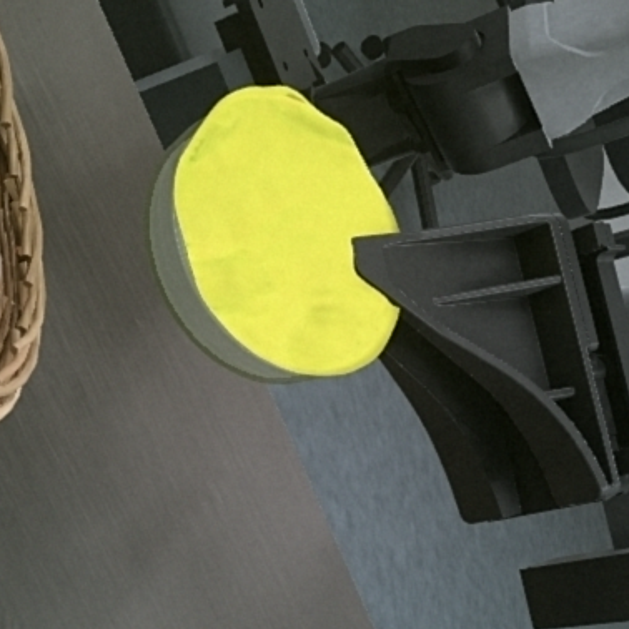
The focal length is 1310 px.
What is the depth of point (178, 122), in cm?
78.9
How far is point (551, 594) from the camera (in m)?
0.51
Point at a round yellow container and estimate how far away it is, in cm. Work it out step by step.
Position in the image: (275, 165)
Edges: (208, 116), (336, 374)
Apparent size = √((336 - 208)² + (374 - 116)²) = 288 px
Actual size ≈ 8.6 cm
Depth = focal length · actual size / apparent size = 1310 · 8.6 / 288 = 39.1 cm
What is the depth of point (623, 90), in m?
0.74
